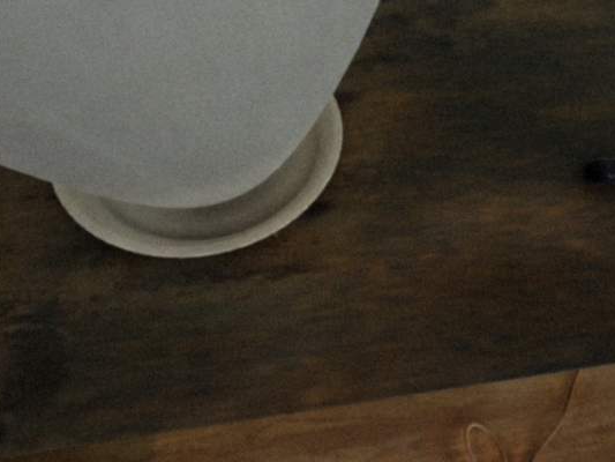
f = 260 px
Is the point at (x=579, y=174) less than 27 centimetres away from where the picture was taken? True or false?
true

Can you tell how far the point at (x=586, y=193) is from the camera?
The camera is 16.9 centimetres from the point at (x=586, y=193).

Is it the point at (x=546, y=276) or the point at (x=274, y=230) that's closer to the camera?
That's the point at (x=274, y=230).

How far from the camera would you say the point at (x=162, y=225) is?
About 13.0 centimetres.

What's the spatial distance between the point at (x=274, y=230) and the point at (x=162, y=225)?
Just about 6.1 centimetres.

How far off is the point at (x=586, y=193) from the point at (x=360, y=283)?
~15.1 centimetres

